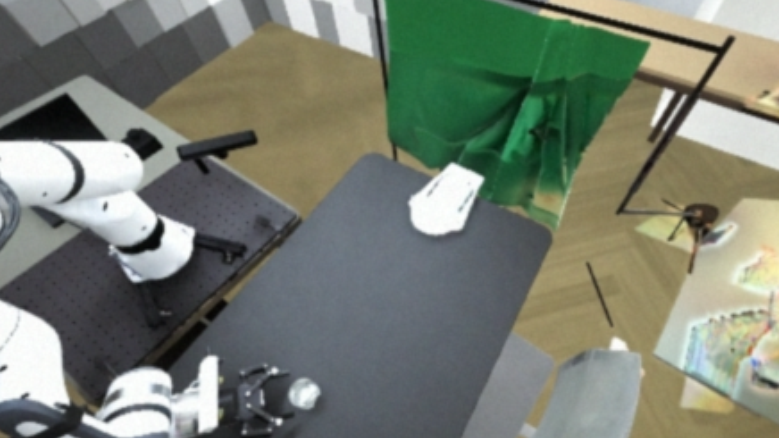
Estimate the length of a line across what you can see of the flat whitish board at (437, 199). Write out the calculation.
Actual size ≈ 16.6 cm
Edge pixels: (420, 191), (467, 212)
Apparent size = √((467 - 420)² + (212 - 191)²) = 51 px
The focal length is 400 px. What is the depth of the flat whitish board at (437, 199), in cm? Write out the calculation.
Depth = focal length × actual size / apparent size = 400 × 16.6 / 51 = 130.2 cm
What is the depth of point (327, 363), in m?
0.982
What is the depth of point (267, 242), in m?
1.154
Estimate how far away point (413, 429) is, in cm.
90.3
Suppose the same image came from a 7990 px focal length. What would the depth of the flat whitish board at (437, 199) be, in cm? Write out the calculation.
Depth = focal length × actual size / apparent size = 7990 × 16.6 / 51 = 2600.7 cm
